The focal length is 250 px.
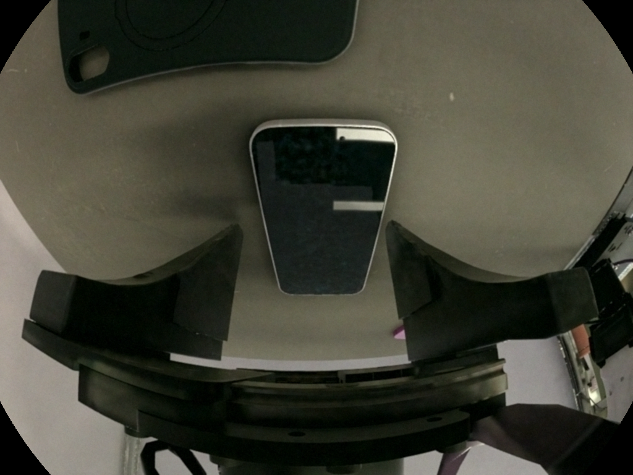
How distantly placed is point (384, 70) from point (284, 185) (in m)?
0.076

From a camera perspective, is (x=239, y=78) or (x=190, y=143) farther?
(x=190, y=143)

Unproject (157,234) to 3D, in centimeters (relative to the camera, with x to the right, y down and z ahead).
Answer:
(-12.4, -0.3, 16.4)

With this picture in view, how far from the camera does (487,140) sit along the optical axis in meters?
0.112

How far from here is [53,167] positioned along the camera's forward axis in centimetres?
10.8

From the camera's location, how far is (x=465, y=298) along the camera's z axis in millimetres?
66

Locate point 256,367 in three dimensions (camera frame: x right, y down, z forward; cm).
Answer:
(-11.9, 25.8, 43.4)

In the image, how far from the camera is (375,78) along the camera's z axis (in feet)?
0.309

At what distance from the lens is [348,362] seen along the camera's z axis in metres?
0.440

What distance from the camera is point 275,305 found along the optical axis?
0.781ft

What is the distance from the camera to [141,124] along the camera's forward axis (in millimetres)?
102

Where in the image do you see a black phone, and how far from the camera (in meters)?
(298, 182), 0.123 meters

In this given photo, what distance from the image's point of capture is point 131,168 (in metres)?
0.121

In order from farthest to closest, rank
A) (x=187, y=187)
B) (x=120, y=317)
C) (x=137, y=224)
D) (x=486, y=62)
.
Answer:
1. (x=137, y=224)
2. (x=187, y=187)
3. (x=486, y=62)
4. (x=120, y=317)

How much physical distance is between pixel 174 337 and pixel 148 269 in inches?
6.61

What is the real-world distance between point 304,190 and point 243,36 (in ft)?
0.267

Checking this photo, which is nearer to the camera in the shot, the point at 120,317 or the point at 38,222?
the point at 120,317

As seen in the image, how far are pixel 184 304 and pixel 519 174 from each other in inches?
8.16
